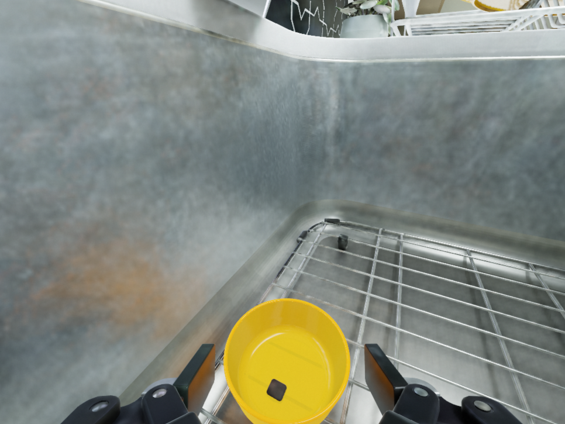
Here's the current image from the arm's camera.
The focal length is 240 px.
### Who is nearer to the camera, the sink grid at (343, 238) or the spot at (207, 155)?
spot at (207, 155)

### What's the camera depth reading for the spot at (110, 158) (centimetres)?
10.4

### Straight-line distance, the sink grid at (343, 238) to the spot at (207, 155) (centimetres)?
19.6

### Depth of the spot at (28, 306) from the viewer (centimetres)?
8.7

### Please determine how far apart the spot at (392, 290) and the spot at (512, 224) are. Report lengths in centimetres.
16.5

### I want to know how far the spot at (396, 285) is from the camera. Report lengths in centimetres.
24.8

### Tell me the distance from the camera to the spot at (392, 290). Report lengths in centimetres.
24.2

### How far from the spot at (28, 306) is the spot at (110, 158) (centimetres)?
6.2

